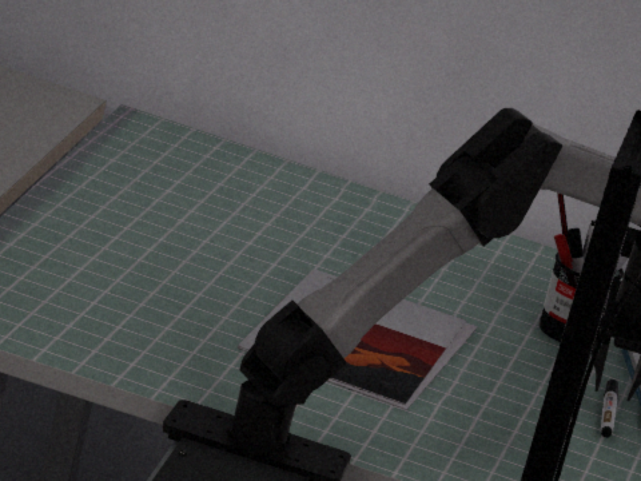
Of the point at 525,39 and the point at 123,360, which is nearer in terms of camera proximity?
the point at 123,360

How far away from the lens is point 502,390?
10.450 feet

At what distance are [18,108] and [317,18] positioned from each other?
425 mm

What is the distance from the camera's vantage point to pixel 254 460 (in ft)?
9.390

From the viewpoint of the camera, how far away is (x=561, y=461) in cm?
260.8

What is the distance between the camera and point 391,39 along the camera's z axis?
3.606m

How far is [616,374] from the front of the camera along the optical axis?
330.2cm

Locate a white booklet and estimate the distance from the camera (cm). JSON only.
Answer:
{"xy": [445, 357], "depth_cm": 322.9}

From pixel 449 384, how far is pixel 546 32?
59.7 cm

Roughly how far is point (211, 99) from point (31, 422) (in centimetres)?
59.6

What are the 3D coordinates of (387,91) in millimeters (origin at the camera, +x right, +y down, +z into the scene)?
(91, -202, 3631)

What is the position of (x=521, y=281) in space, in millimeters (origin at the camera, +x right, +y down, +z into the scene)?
(263, 53, 3503)

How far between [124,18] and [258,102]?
0.220m

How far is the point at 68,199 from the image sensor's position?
11.182 ft

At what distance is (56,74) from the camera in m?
3.767

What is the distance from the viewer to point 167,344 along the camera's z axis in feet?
10.156

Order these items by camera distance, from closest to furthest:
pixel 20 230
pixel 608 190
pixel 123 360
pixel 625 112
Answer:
1. pixel 608 190
2. pixel 123 360
3. pixel 20 230
4. pixel 625 112

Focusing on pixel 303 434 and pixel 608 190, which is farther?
pixel 303 434
